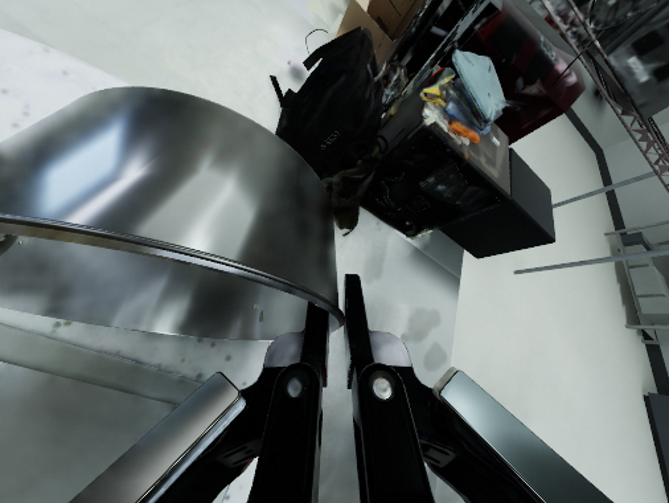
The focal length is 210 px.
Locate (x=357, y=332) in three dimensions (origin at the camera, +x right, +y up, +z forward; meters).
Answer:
(0.007, -0.026, 0.067)

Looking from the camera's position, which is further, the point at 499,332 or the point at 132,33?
the point at 499,332

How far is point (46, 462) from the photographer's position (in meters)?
0.140

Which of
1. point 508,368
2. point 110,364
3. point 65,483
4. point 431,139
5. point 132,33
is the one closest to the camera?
point 110,364

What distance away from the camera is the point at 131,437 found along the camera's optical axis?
0.160 metres

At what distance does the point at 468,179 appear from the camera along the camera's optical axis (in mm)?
756

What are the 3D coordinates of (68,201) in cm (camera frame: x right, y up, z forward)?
(-4.5, 0.8, 3.6)

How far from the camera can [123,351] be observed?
123 mm

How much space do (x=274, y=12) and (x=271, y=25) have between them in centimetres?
10.4

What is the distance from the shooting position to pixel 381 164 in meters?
0.743

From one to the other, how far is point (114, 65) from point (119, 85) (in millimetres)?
887

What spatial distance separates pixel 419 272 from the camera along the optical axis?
1.057 metres

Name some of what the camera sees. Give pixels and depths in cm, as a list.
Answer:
- silver pot [95,174]: 4.0 cm
- dark bag [345,180]: 73.8 cm
- backpack [351,69]: 54.0 cm

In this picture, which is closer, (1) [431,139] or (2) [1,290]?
(2) [1,290]

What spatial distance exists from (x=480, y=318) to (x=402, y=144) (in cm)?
106.5

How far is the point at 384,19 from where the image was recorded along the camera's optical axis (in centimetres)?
84.7

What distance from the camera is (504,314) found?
129.1 centimetres

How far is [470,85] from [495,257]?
48.92 inches
